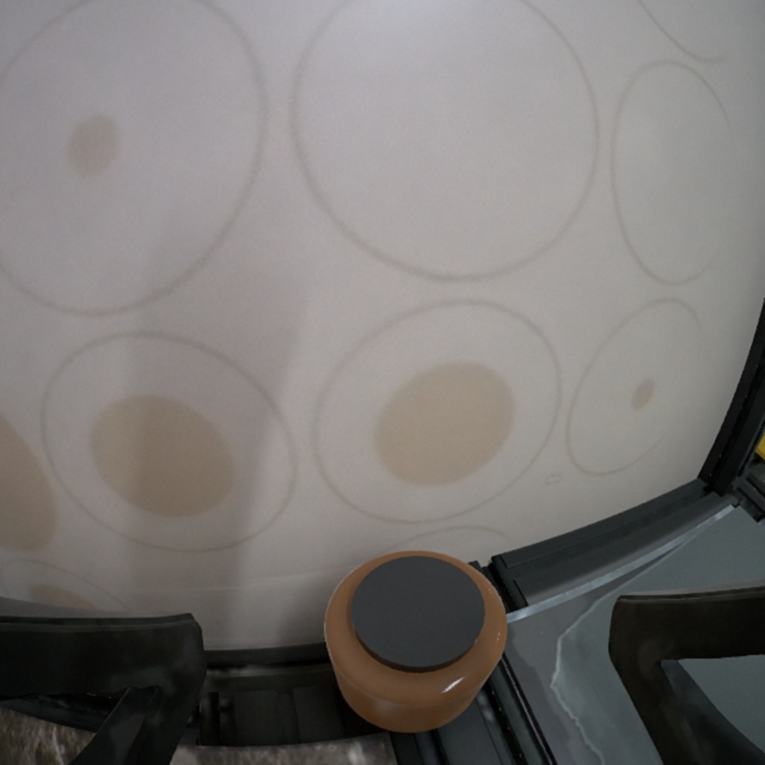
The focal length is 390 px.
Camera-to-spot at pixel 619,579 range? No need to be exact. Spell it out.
Seventeen centimetres.
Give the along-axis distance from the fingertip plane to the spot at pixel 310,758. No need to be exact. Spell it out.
Five centimetres.
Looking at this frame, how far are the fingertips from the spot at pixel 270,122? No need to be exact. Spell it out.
Thirteen centimetres.
